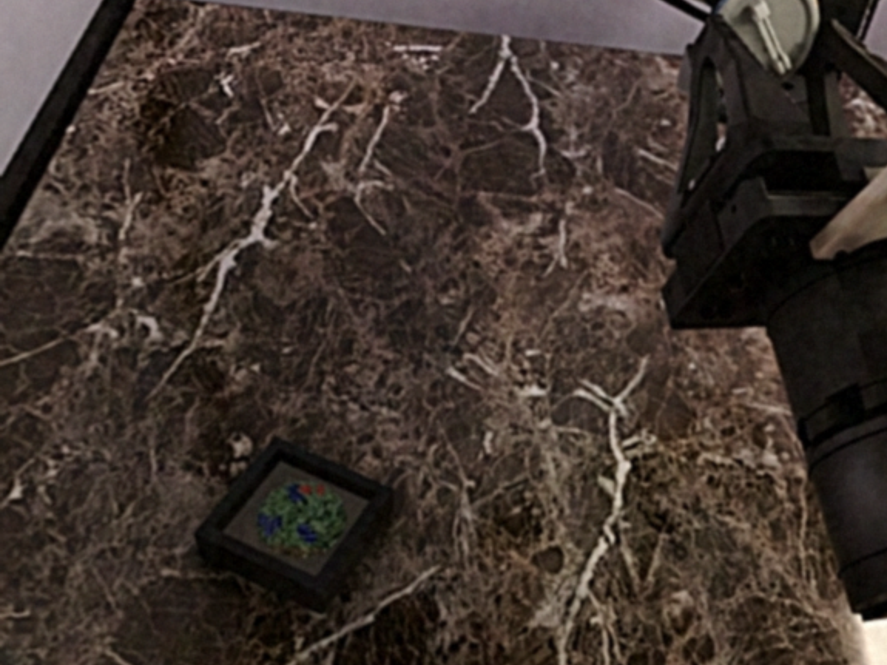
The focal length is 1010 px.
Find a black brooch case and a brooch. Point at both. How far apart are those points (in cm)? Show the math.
Black brooch case: at (218, 533), depth: about 47.5 cm
Brooch: at (290, 525), depth: about 49.0 cm
Offset across the image: about 3.1 cm
Depth offset = 49.0 - 47.5 = 1.5 cm
Total distance = sqrt(offset across the image^2 + depth offset^2) = sqrt(3.1^2 + 1.5^2) = 3.4 cm
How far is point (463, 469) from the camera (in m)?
0.54
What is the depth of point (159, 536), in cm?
49.5
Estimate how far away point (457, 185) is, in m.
0.69
